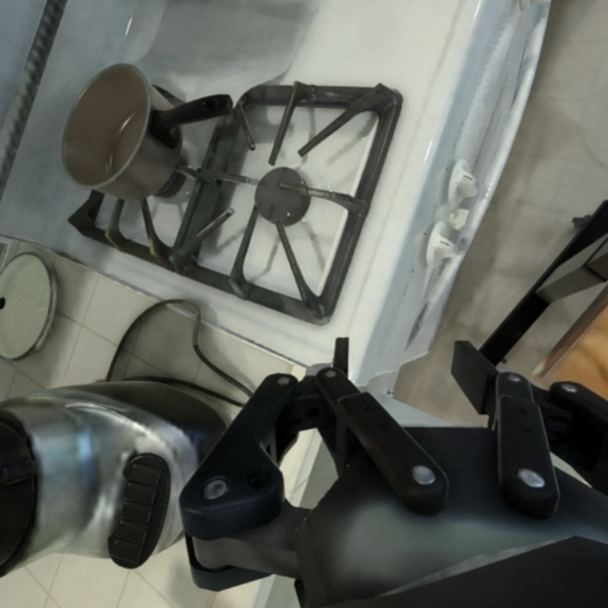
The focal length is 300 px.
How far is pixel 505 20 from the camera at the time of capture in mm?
312

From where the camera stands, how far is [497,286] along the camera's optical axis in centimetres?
98.4

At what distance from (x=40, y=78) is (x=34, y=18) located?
0.521 ft

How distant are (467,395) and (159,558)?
0.41m

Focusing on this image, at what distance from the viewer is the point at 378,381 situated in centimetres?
68.5

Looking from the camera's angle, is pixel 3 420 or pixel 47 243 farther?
pixel 47 243

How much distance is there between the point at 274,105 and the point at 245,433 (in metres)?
0.42

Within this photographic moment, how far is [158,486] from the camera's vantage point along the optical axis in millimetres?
283

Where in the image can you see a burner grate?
(385,108)

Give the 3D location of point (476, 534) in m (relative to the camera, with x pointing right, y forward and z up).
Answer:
(0.038, 0.059, -0.049)

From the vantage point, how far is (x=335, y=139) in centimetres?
36.6

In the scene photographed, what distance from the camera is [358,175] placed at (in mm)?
330

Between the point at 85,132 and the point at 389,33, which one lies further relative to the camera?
the point at 85,132

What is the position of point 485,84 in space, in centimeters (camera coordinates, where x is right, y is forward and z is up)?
(22.5, 32.2, 26.3)

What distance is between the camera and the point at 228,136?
1.334 feet

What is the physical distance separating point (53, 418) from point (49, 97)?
49.7 centimetres

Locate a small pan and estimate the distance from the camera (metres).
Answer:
(134,140), 0.454 metres

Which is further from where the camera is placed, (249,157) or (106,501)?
(249,157)

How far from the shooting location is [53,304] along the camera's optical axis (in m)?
0.49
